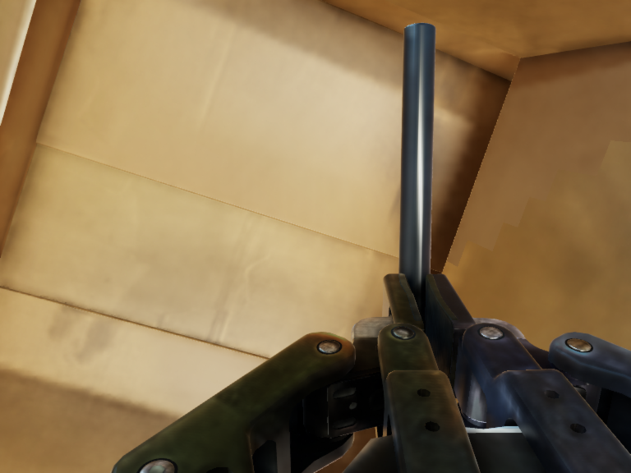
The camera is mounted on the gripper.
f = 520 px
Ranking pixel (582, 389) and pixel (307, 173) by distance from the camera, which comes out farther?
Pixel (307, 173) lies farther out.
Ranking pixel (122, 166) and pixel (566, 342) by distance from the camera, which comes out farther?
Pixel (122, 166) lies farther out.
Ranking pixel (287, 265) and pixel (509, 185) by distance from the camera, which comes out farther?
Pixel (287, 265) lies farther out.
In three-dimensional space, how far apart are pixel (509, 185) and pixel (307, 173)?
Best guess: 0.159 meters.
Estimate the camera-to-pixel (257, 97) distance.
Around 0.398 meters.
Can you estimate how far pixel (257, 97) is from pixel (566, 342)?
roughly 0.325 meters
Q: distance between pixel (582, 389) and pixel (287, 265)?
0.324 meters or so.
